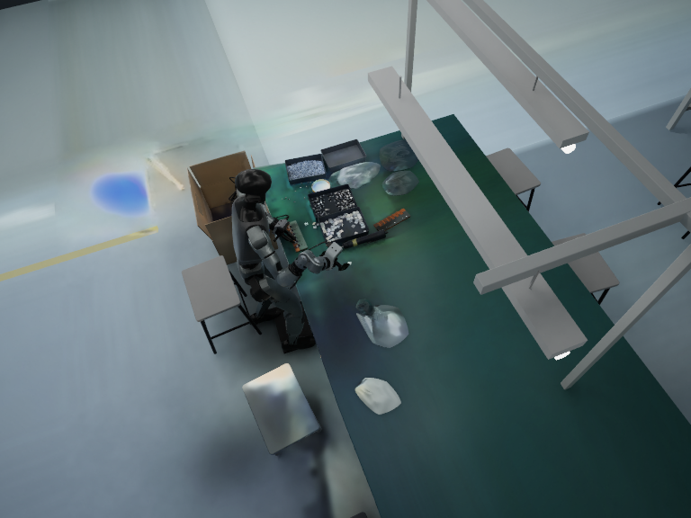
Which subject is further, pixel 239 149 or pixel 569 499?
pixel 239 149

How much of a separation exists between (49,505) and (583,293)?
279.1cm

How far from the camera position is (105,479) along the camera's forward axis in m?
2.505

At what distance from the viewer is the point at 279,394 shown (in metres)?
2.252

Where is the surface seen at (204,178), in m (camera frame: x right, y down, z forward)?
(-0.928, -0.531, 3.188)

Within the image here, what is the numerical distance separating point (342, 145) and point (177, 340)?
4.987ft

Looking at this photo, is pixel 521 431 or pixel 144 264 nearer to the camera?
pixel 521 431

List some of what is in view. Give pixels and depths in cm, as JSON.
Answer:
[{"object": "clear bag", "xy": [406, 181], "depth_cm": 251.6}, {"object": "stool", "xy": [287, 398], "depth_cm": 223.8}]

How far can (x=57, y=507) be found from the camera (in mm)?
2445

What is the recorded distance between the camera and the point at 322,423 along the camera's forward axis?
260.4 centimetres

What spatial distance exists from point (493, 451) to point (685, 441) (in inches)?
27.52

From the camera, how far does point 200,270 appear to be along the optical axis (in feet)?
8.718

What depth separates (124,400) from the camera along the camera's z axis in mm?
2733

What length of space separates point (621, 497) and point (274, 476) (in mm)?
1562

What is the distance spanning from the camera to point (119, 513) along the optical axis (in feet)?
7.924

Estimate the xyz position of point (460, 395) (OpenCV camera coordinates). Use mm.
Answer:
(453, 539, 1911)

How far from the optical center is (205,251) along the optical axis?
3.276 metres

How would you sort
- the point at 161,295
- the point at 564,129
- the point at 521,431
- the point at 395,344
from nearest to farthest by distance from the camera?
the point at 564,129
the point at 521,431
the point at 395,344
the point at 161,295
